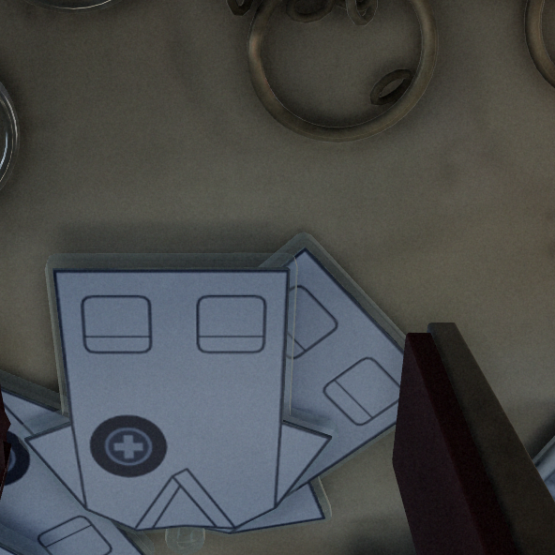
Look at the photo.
So how far away from us is the white plastic tag at pixel (175, 324) in this picture? Use a full sentence. The camera is separated from the white plastic tag at pixel (175, 324) by 148 millimetres.
Now determine: the surface at (481, 174) or the surface at (491, 528), which is farther from the camera? Use a full sentence. In terms of distance to the camera, between the surface at (481, 174) and the surface at (491, 528) the larger belongs to the surface at (481, 174).
What's the depth of the surface at (435, 118) in this frame? Use a full sentence. Seen from the camera, the surface at (435, 118) lies at a depth of 144 millimetres.
Which is the closer of the two, the surface at (462, 436) or the surface at (81, 383)? Use a full sentence. Out of the surface at (462, 436) and the surface at (81, 383), closest to the camera is the surface at (462, 436).
Check whether the distance from the camera to the surface at (232, 501) exceeds 350 millimetres. Write 1 for yes and 0 for no. 0
How far is the surface at (535, 191) from me, looking through this camera? Use a full sentence. Along the camera's viewing axis, the surface at (535, 191) is 150 millimetres out.
what is distance between the white plastic tag at pixel (175, 324) and the surface at (491, 528)
Use a full sentence. The Euclidean distance from the white plastic tag at pixel (175, 324) to the surface at (491, 528) measures 66 millimetres.
Can you estimate how far the surface at (462, 436) is from the surface at (435, 118)? Use a full sentence. The distance from the surface at (435, 118) to the surface at (462, 436) is 53 millimetres.
